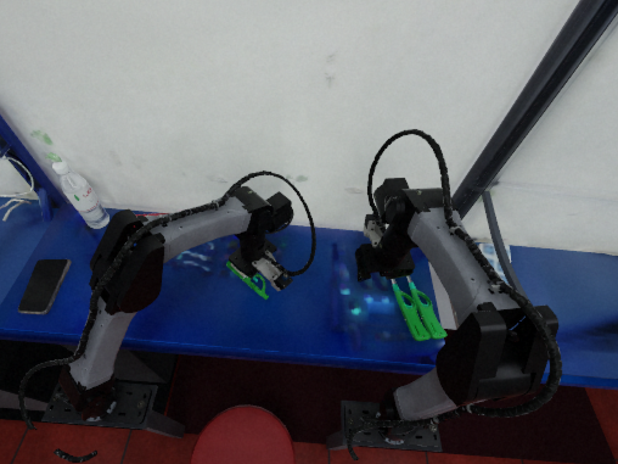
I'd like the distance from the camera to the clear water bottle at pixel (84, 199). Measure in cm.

The clear water bottle at pixel (84, 199) appears at a camera distance of 79.9 cm.

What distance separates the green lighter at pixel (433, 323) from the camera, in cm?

Measured from the camera, the green lighter at pixel (433, 323) is 81.8 cm away.

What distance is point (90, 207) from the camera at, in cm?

Point (90, 207) is at a depth of 82.5 cm.

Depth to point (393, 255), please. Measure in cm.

The distance from the camera to point (393, 255) is 60.1 cm.

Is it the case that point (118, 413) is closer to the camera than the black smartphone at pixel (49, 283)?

yes

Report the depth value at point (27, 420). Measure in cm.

Along the camera's viewing axis, point (27, 420) is 55.8 cm out.

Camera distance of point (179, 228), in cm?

The depth at point (179, 228) is 46.9 cm.

